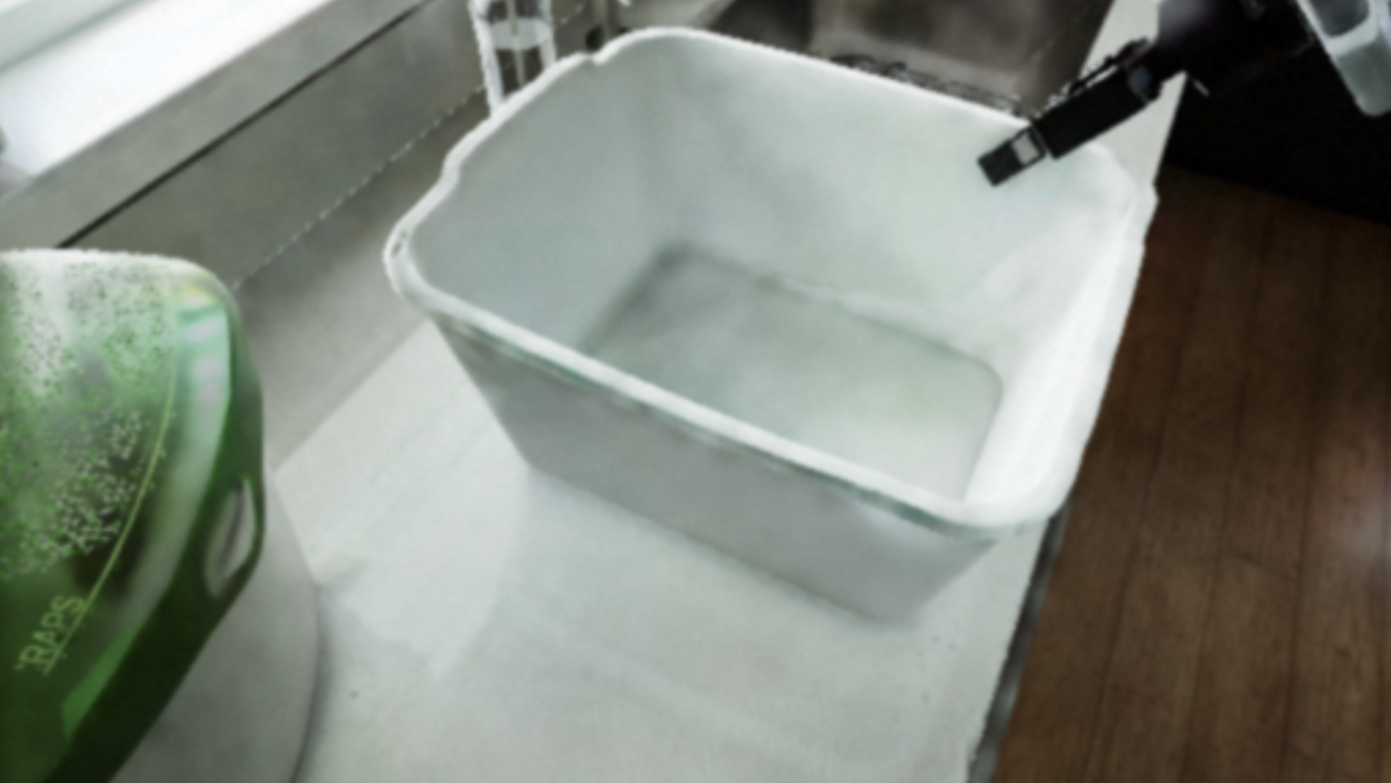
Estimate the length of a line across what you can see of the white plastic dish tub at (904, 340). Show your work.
Physical size ≈ 36.3 cm
Edge pixels: (424, 199), (1094, 417)
Size in the image = sqrt((1094 - 424)^2 + (417 - 199)^2) = 705 px
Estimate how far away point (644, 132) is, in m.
0.670
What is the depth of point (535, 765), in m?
0.489
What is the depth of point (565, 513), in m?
0.591
